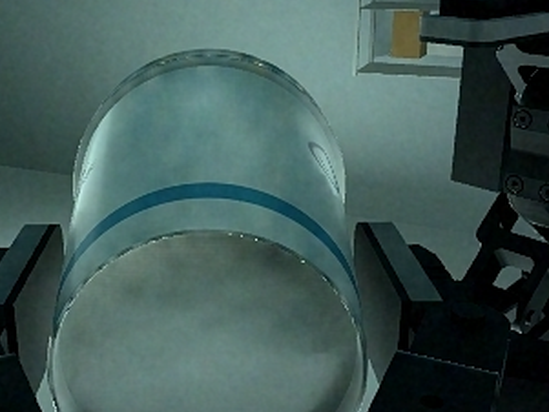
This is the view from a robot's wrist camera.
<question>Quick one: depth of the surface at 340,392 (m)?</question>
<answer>0.130m.</answer>
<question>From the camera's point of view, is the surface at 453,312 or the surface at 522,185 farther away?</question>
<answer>The surface at 522,185.</answer>
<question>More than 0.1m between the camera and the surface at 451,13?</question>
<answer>Yes.</answer>
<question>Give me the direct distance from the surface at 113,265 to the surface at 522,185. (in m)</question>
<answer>0.182m.</answer>
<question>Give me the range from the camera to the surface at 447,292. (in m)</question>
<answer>0.132m.</answer>
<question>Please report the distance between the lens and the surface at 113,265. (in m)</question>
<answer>0.119m.</answer>
